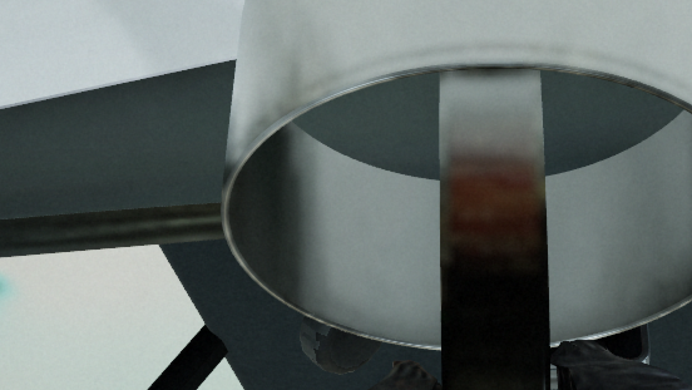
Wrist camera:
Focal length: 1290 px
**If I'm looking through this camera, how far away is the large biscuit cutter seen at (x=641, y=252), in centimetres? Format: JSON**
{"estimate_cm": 20.6}

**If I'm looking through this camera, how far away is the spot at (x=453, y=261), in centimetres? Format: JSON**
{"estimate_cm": 14.0}

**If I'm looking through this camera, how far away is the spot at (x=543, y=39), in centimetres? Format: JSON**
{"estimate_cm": 15.1}

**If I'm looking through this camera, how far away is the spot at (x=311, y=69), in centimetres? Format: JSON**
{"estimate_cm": 16.0}

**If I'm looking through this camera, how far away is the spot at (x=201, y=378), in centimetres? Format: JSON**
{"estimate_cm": 78.8}

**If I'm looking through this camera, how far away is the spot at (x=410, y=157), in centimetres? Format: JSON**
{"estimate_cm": 33.4}

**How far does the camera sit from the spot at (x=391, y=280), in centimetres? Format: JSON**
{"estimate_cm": 21.5}

